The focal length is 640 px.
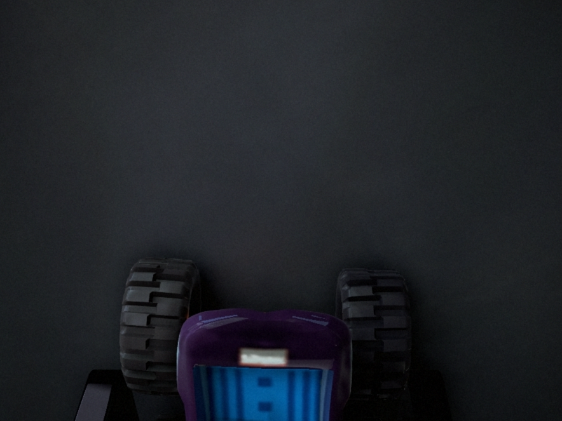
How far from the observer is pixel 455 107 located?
0.12m

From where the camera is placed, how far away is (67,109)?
12.0cm

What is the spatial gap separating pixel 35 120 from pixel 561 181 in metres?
0.10

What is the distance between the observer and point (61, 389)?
0.15 m

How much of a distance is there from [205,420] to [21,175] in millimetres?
61

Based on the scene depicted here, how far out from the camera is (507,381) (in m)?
0.15

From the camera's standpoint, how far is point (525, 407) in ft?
0.49

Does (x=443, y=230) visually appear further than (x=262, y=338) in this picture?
Yes

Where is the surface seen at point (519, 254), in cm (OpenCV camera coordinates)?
(5.0, 0.9, 13.2)

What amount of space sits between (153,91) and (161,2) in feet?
0.05

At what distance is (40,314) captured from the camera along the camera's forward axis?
0.458ft

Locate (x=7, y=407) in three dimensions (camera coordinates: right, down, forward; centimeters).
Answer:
(-6.4, 4.6, 15.1)

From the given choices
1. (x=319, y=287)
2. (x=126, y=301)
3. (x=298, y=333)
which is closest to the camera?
(x=298, y=333)

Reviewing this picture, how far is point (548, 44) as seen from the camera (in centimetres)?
11.4

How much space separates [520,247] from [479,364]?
0.099ft

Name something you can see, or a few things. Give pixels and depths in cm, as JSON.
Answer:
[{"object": "toy monster truck", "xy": [236, 363], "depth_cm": 9.1}]

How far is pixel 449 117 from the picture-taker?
0.393ft

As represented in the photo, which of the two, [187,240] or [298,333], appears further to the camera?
[187,240]
